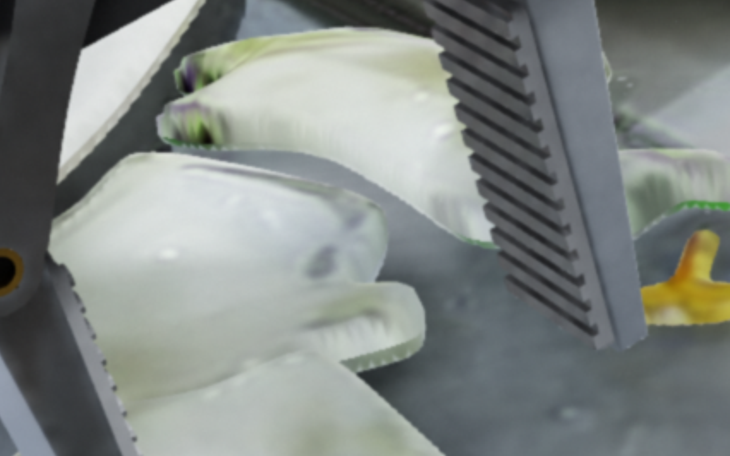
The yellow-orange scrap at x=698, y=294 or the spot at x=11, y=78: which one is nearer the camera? spot at x=11, y=78
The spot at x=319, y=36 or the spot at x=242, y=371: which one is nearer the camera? spot at x=242, y=371
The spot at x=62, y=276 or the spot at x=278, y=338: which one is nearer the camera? spot at x=62, y=276
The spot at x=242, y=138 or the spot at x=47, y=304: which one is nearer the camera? spot at x=47, y=304
